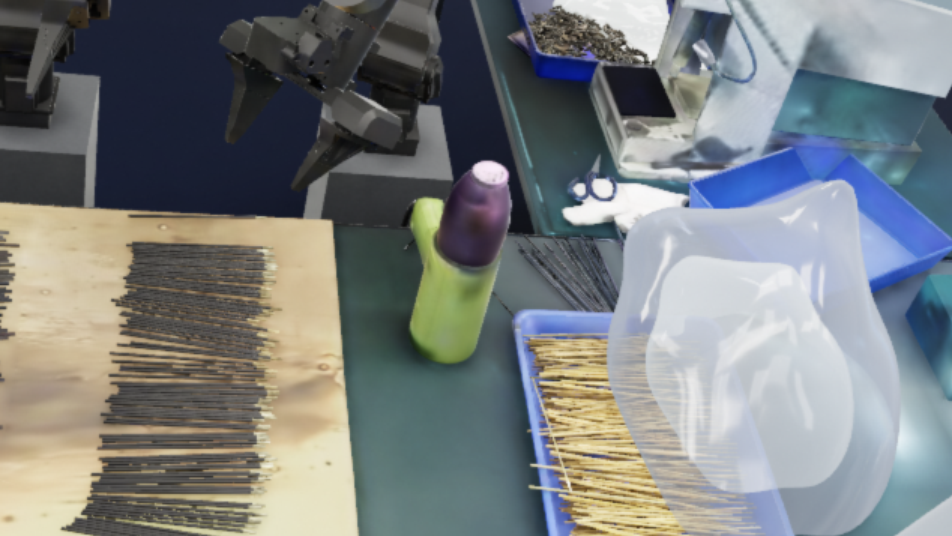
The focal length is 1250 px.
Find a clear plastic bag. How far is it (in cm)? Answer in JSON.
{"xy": [732, 371], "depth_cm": 108.8}
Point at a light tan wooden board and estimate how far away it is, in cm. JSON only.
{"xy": [41, 440], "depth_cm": 100.4}
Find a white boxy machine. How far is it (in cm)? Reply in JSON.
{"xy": [832, 66], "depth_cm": 148.4}
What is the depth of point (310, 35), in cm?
103.1
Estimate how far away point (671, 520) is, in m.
1.083
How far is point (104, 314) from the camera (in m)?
1.127
